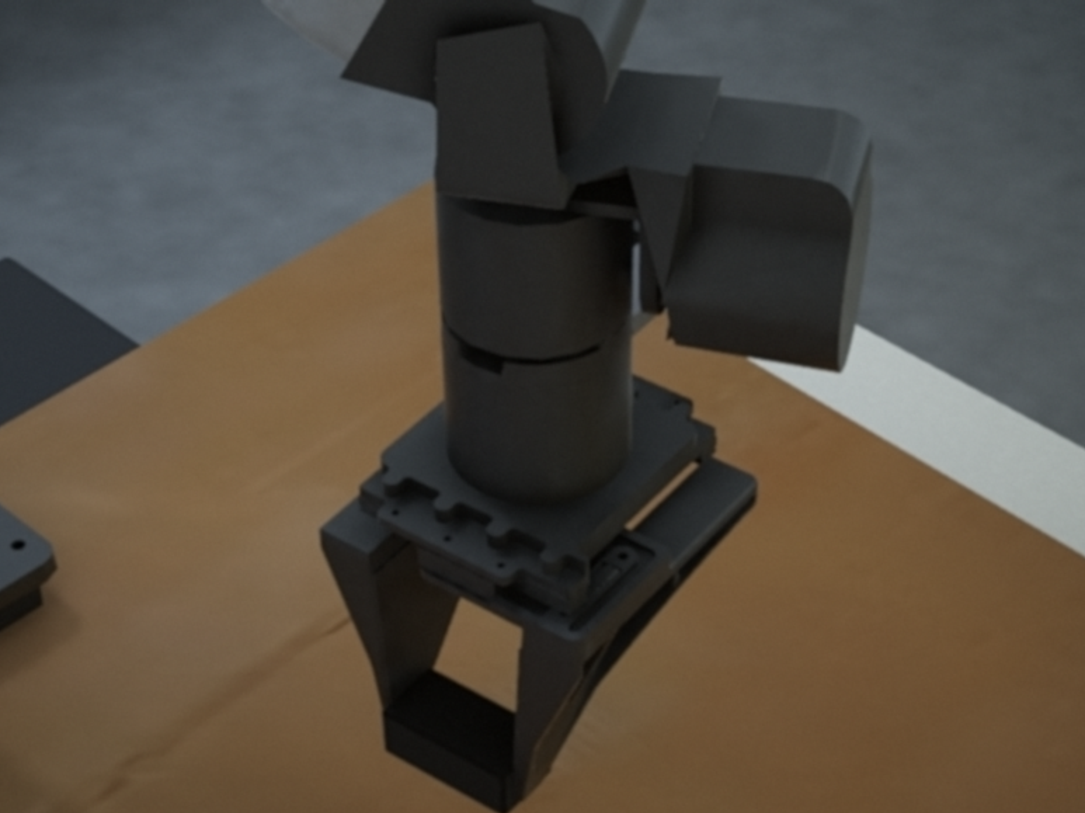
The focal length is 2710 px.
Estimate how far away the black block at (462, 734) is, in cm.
87.5
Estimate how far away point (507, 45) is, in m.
0.699
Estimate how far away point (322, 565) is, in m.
1.053
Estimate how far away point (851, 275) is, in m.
0.746
